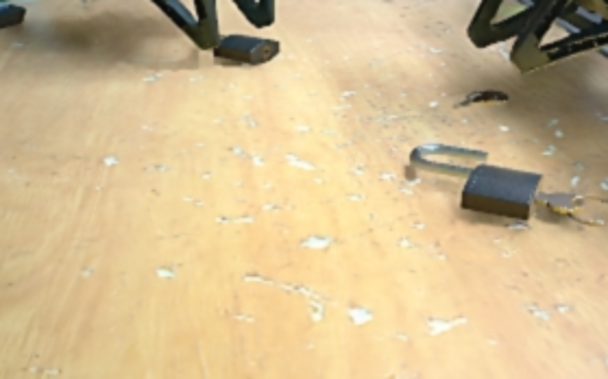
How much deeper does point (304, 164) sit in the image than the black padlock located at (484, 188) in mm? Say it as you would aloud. fifty-four millimetres
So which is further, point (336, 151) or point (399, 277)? point (336, 151)
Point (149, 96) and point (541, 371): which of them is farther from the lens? point (149, 96)
